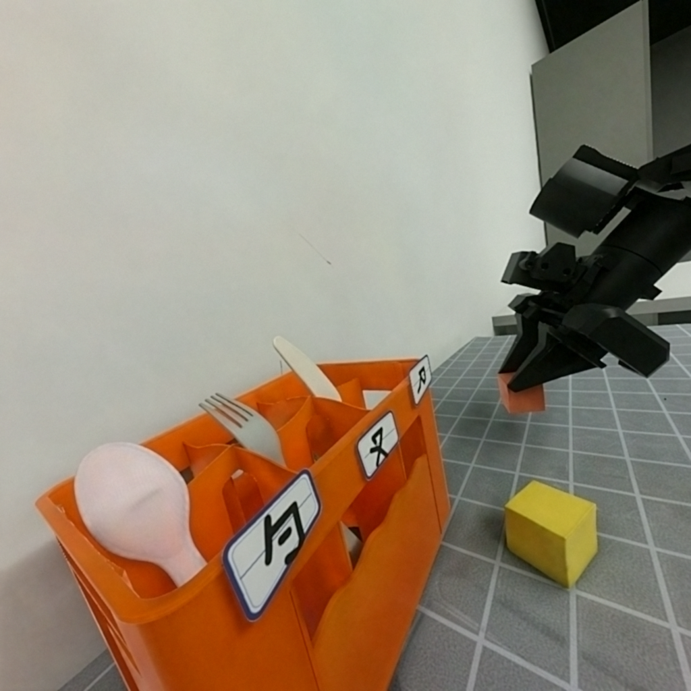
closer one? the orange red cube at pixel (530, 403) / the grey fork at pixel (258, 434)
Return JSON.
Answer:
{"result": "grey fork"}
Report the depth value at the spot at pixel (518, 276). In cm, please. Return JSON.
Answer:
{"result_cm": 27.7}
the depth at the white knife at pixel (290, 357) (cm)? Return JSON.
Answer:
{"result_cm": 19.5}
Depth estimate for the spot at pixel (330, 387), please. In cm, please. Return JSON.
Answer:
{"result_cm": 21.7}
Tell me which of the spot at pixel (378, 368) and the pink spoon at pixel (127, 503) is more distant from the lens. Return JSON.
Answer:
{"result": "spot at pixel (378, 368)"}
